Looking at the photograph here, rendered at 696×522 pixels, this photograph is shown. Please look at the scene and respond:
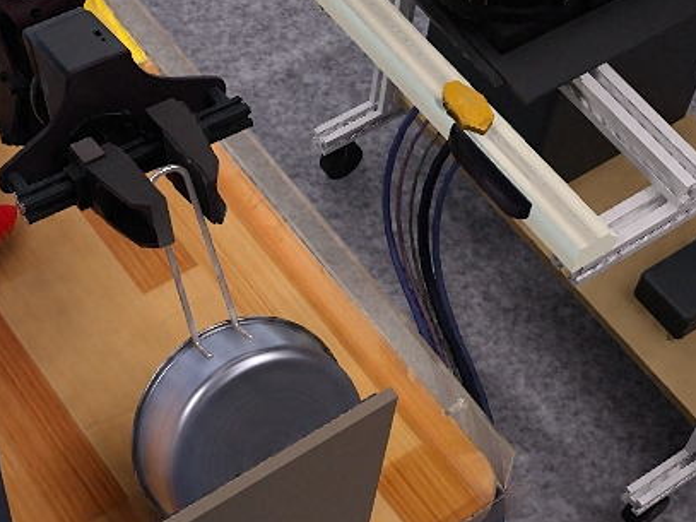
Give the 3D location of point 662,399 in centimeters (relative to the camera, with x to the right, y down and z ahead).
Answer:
(28.2, 12.4, 144.1)

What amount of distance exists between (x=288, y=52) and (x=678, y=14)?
808mm

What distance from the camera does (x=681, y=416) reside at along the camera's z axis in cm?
143.2

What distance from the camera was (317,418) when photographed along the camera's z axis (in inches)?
25.39

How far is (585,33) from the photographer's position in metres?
0.85

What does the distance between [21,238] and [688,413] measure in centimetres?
74.0

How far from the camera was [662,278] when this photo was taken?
1.36 m

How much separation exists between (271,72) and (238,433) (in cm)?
102.4

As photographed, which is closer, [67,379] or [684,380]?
[67,379]

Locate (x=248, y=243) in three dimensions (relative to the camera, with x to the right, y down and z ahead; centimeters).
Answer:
(-4.8, -0.8, 76.6)

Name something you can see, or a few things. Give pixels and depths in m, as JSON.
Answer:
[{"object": "silver metal vessel", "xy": [209, 435], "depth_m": 0.622}]

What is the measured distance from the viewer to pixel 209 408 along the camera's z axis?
61.8 cm

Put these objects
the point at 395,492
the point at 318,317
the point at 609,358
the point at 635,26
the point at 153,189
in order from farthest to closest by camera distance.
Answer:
the point at 609,358 → the point at 635,26 → the point at 318,317 → the point at 395,492 → the point at 153,189

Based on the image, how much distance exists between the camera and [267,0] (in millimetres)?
1674

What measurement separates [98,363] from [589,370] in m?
0.80

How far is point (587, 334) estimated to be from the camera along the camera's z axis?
4.833 ft

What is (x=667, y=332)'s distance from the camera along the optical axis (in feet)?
4.51

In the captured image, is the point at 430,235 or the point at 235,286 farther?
the point at 430,235
